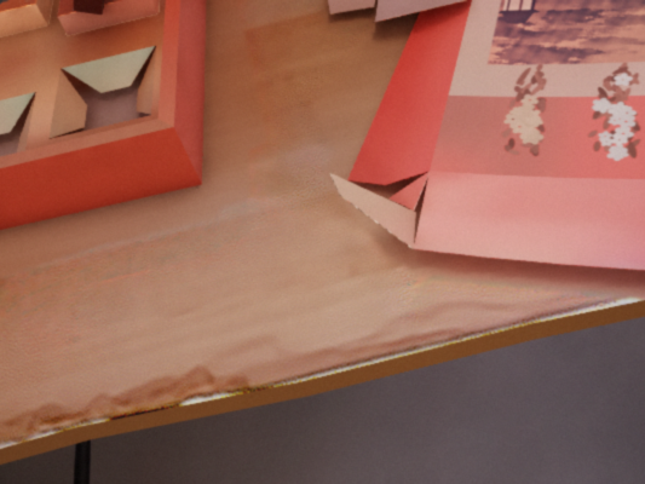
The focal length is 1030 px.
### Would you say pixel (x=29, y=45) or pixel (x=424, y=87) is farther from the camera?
Pixel (x=29, y=45) is the more distant one.

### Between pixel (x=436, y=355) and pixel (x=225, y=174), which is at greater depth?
Pixel (x=225, y=174), by depth.

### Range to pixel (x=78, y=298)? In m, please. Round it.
The camera is 0.75 m from pixel (x=78, y=298).

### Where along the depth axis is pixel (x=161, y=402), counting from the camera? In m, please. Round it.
0.67 m from the camera.

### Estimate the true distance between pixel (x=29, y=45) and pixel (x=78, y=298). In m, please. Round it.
Close to 0.27 m.

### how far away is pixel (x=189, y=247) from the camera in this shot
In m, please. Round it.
Maybe 0.75 m.

